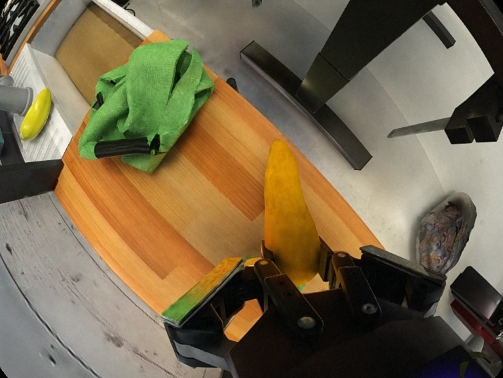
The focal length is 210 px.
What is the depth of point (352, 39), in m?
0.255
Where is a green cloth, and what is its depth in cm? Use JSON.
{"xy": [140, 102], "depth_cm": 14.8}
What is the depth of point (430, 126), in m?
0.156
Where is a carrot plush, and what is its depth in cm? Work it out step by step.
Pixel: (284, 185)
Endpoints: (264, 222), (308, 209)
Size in the image = sqrt((308 - 264)^2 + (222 - 209)^2) = 46 px
Physical size ≈ 3.1 cm
Distance = focal length * physical size / size in the image = 210 * 3.1 / 46 = 14.2 cm
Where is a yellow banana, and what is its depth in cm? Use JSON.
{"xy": [43, 100], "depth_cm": 16.3}
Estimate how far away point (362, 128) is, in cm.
72.4
